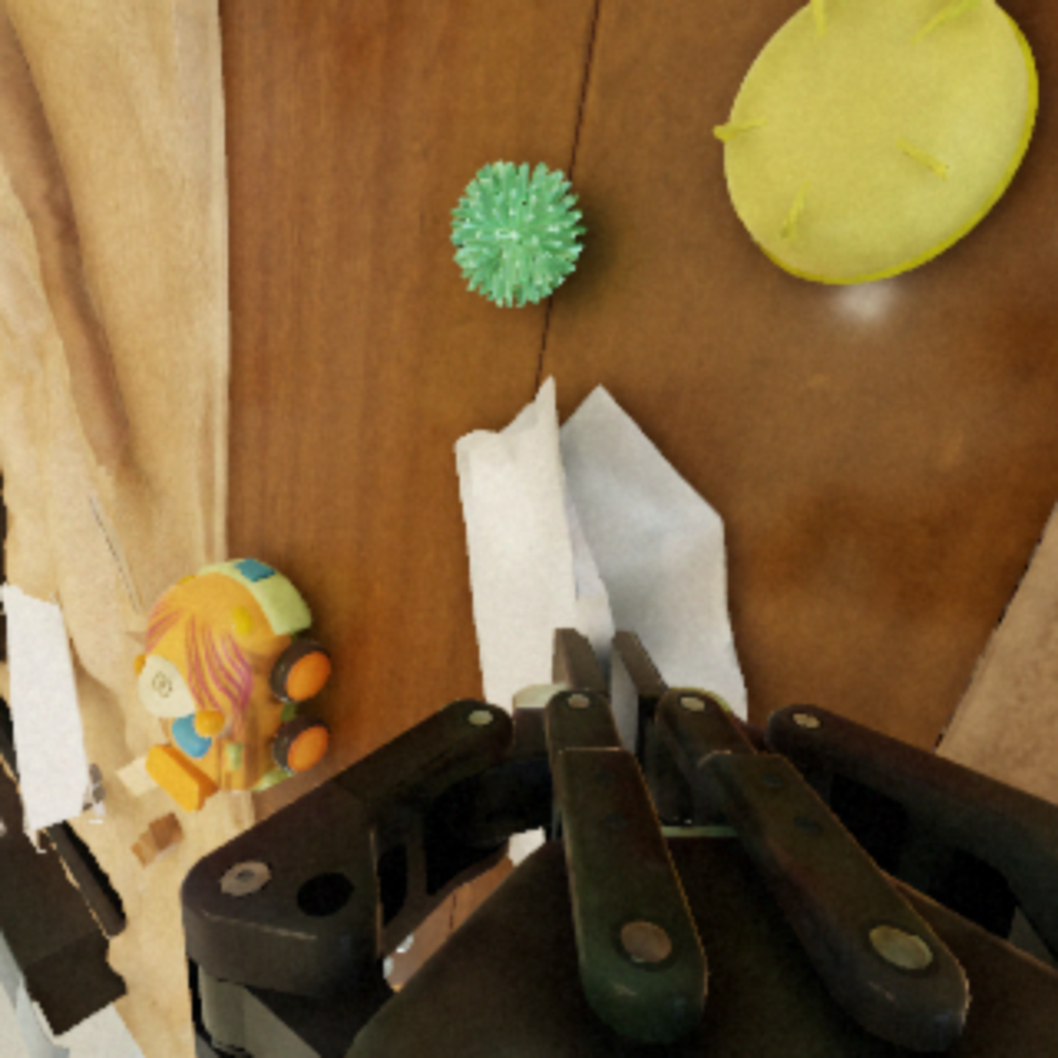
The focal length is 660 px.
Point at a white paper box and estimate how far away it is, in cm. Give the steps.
Pixel: (28, 639)
Edges: (25, 595), (60, 819)
Size in pixels = √((60 - 25)² + (819 - 595)²) = 227 px
True size ≈ 16.1 cm
Distance = focal length × true size / size in pixels = 660 × 16.1 / 227 = 46.8 cm
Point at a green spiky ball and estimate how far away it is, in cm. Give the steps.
Pixel: (500, 219)
Edges: (517, 165), (517, 300)
Size in pixels = 300 - 165 = 135 px
True size ≈ 3.8 cm
Distance = focal length × true size / size in pixels = 660 × 3.8 / 135 = 18.6 cm
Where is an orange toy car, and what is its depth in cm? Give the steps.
Pixel: (223, 732)
Edges: (219, 562), (247, 789)
Size in pixels = √((247 - 219)² + (789 - 562)²) = 229 px
True size ≈ 11.6 cm
Distance = focal length × true size / size in pixels = 660 × 11.6 / 229 = 33.4 cm
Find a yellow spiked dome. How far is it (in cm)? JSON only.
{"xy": [811, 163], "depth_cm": 13.1}
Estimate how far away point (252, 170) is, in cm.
29.4
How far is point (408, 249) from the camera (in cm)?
24.7
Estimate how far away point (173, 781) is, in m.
0.333
